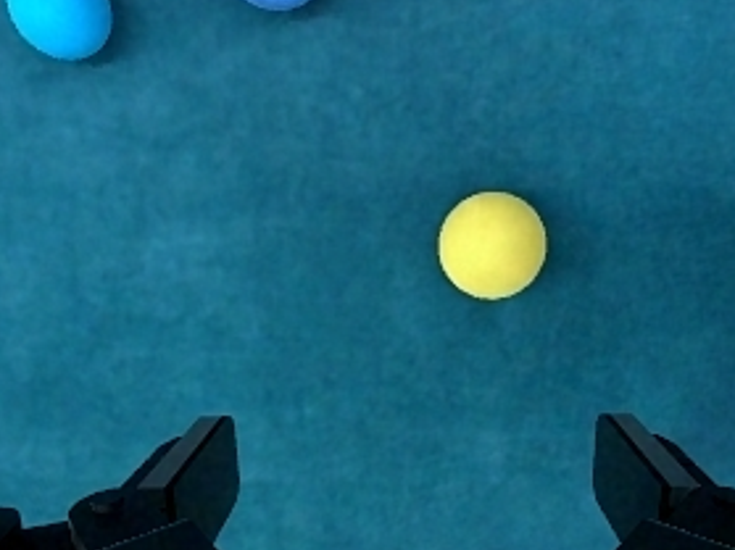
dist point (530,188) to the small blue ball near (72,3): 0.273 m
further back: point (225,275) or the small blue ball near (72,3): point (225,275)
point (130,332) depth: 0.412 m
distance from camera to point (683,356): 0.391 m
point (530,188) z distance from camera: 0.382 m
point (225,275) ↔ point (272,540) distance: 0.197 m
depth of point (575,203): 0.381 m
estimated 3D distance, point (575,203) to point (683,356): 0.127 m
